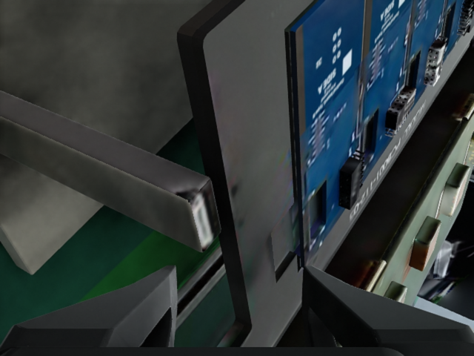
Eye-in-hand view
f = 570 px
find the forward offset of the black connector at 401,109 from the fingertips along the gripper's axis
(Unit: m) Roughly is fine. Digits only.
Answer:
0.08
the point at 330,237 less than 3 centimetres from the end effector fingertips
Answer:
Nope
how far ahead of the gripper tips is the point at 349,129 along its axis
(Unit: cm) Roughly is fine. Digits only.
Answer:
5
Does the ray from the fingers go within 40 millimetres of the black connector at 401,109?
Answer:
Nope
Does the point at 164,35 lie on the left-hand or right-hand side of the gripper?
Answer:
left
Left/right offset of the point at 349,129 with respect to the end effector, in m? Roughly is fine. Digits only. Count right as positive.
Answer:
0.04
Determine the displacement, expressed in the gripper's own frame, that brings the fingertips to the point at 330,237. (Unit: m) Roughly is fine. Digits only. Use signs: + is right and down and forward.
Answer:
0.04, 0.02, 0.07
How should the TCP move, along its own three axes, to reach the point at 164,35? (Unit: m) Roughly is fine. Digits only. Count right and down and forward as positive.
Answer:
-0.03, -0.06, 0.12
